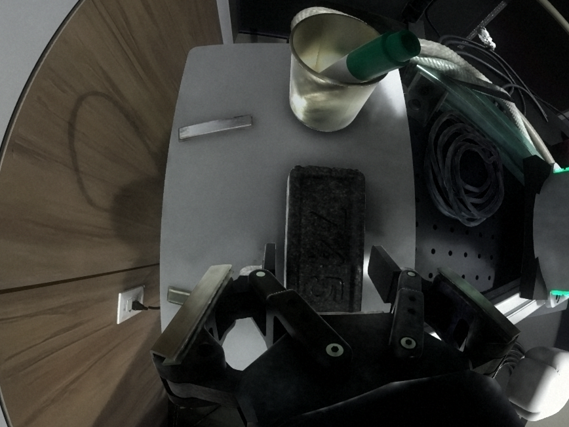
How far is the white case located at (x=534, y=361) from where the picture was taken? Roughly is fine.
19cm.

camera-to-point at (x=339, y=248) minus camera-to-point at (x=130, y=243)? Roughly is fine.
-40cm.

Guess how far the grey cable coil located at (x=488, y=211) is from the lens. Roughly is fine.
22cm.

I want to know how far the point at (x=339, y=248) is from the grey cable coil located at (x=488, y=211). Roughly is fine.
20cm.

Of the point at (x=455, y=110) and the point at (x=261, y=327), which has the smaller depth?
The point at (x=261, y=327).

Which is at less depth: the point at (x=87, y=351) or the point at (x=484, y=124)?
The point at (x=484, y=124).

